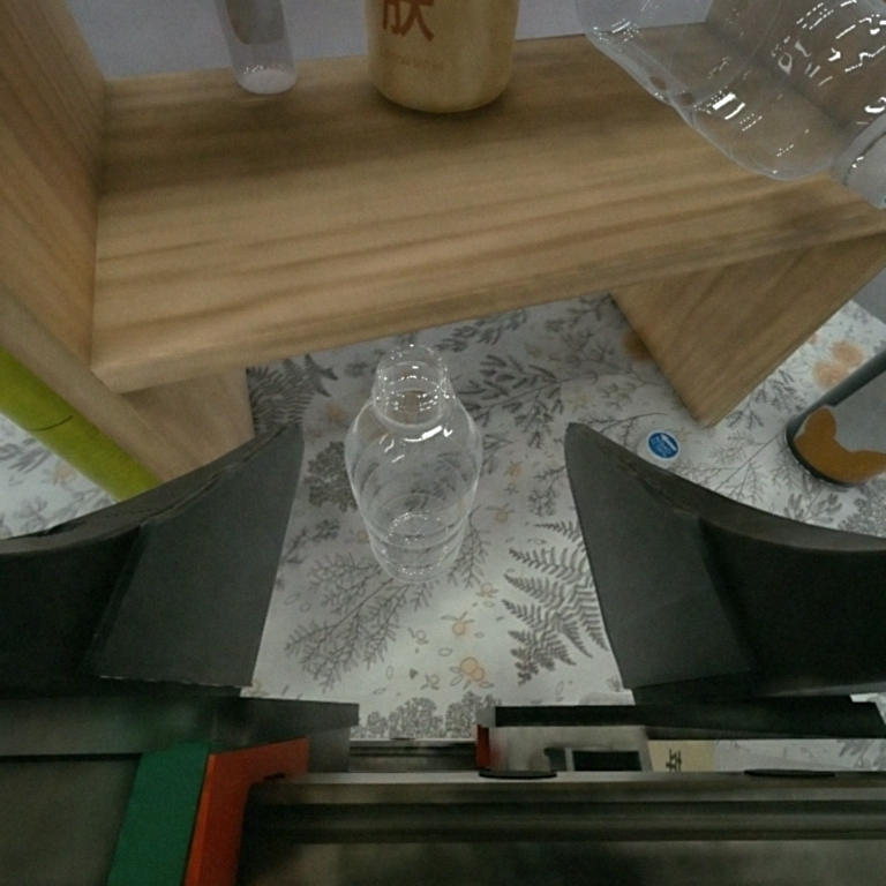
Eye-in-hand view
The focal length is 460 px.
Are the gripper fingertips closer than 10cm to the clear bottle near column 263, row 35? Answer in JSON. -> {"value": false}
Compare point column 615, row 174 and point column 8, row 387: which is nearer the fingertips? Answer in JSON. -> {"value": "point column 615, row 174"}
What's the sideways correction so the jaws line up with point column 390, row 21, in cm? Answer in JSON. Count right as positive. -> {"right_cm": -1.9}
